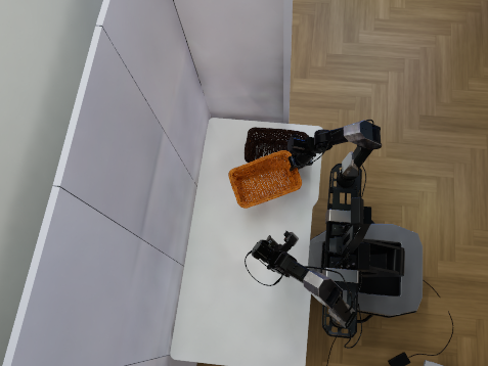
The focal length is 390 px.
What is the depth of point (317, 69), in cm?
295.7
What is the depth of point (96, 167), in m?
0.96
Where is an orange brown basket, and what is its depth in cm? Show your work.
Pixel: (251, 172)
Edge pixels: (257, 159), (272, 199)
Size in the image = √((272 − 257)² + (199 − 159)²) = 43 px
True size ≈ 19.5 cm
Depth = focal length × true size ÷ size in the image = 390 × 19.5 ÷ 43 = 176.9 cm
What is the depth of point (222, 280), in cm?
180.4
